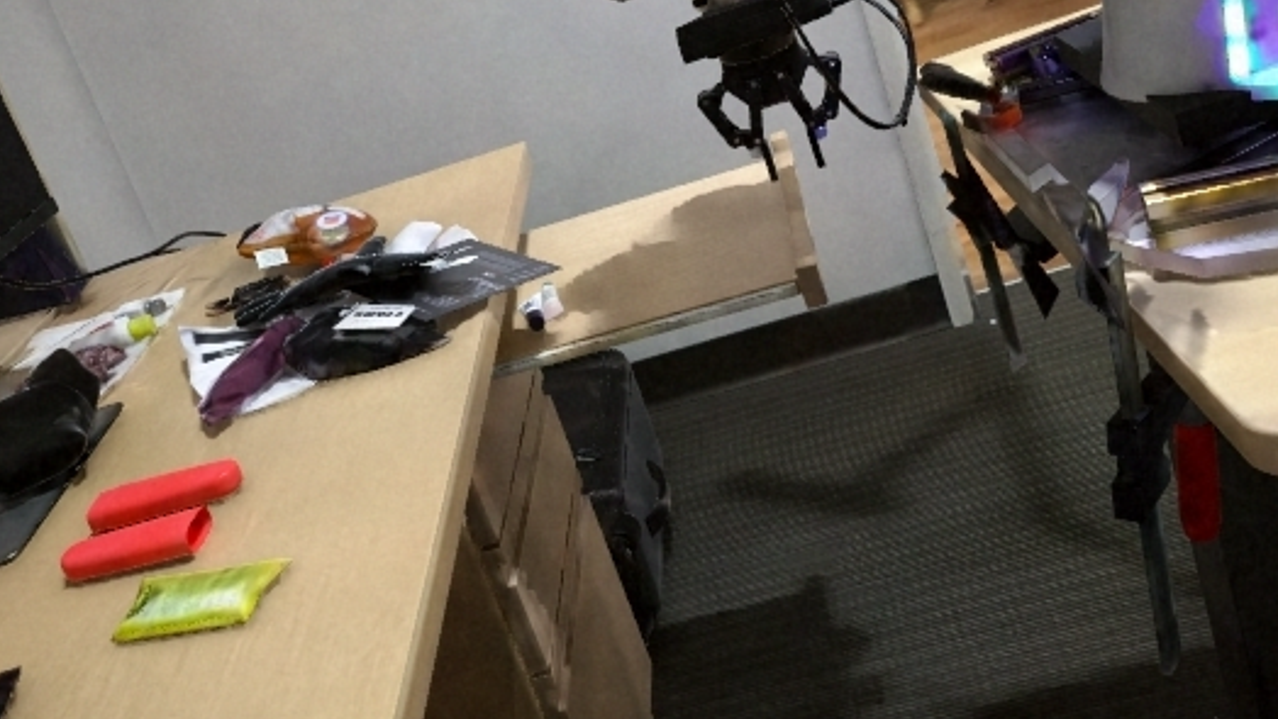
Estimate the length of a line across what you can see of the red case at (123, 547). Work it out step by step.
True size ≈ 10.4 cm
Endpoints: (61, 563), (211, 526)
Size in pixels = sqrt((211 - 61)^2 + (563 - 526)^2) = 154 px
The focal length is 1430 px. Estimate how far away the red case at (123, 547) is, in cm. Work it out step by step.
Distance from the camera = focal length * true size / size in pixels = 1430 * 10.4 / 154 = 96.6 cm
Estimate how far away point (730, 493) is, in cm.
225.7
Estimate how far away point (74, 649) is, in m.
0.903
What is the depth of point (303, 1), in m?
2.397
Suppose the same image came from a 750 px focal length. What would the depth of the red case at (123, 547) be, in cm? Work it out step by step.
Distance from the camera = focal length * true size / size in pixels = 750 * 10.4 / 154 = 50.6 cm
